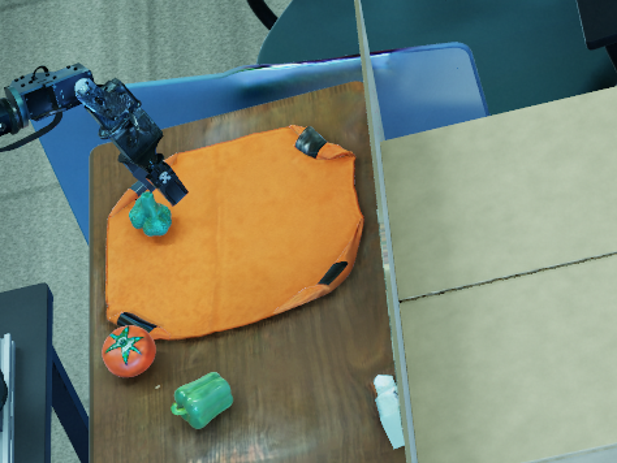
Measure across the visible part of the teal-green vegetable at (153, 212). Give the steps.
Actual size: about 3.9 cm
Edges: (139, 228), (162, 204)
Size in the image = sqrt((162 - 139)^2 + (228 - 204)^2) = 33 px
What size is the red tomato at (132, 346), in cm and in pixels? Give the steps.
Actual size: about 5.8 cm
Edges: (109, 370), (147, 332)
Size in the image = sqrt((147 - 109)^2 + (370 - 332)^2) = 54 px
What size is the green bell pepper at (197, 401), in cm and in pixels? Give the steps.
Actual size: about 5.9 cm
Edges: (181, 415), (224, 380)
Size in the image = sqrt((224 - 181)^2 + (415 - 380)^2) = 55 px
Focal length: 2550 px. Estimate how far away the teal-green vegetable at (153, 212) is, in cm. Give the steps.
Depth = focal length * actual size / size in the image = 2550 * 3.9 / 33 = 301.4 cm
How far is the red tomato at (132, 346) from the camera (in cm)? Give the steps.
Depth = focal length * actual size / size in the image = 2550 * 5.8 / 54 = 273.9 cm
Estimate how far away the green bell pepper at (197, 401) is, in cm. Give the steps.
Depth = focal length * actual size / size in the image = 2550 * 5.9 / 55 = 273.5 cm
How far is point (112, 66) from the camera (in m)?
4.410
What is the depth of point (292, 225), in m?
2.908
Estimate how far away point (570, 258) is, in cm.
268.5
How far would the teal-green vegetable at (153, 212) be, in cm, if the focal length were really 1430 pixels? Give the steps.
Depth = focal length * actual size / size in the image = 1430 * 3.9 / 33 = 169.0 cm
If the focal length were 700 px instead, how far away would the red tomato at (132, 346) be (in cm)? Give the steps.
Depth = focal length * actual size / size in the image = 700 * 5.8 / 54 = 75.2 cm
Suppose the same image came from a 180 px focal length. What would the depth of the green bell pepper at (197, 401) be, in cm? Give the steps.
Depth = focal length * actual size / size in the image = 180 * 5.9 / 55 = 19.3 cm
